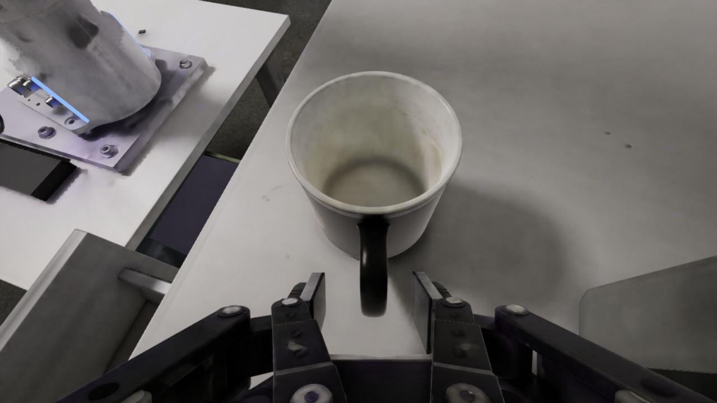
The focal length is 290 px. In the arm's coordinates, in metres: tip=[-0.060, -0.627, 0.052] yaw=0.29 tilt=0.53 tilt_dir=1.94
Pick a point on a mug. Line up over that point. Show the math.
Mug: at (384, 151)
Where the gripper would land: (367, 295)
Gap right in the picture ≈ 0.014 m
Gap up in the picture ≈ 0.112 m
Picture right, in the arm's axes = (cos(yaw), sin(yaw)) = (cos(0.29), sin(0.29)) = (0.958, 0.286)
Picture up, in the arm's axes = (-sin(yaw), cos(yaw)) = (-0.286, 0.958)
Move = gap right × picture right + gap up × picture up = 0.014 × (0.958, 0.286) + 0.112 × (-0.286, 0.958) = (-0.019, 0.111) m
Goal = tip + move = (-0.060, -0.627) + (-0.019, 0.111) = (-0.079, -0.516) m
Length of the move = √((-0.019)² + 0.111²) = 0.113 m
Already lined up (within 0.02 m)? 0.113 ≥ 0.02, so no
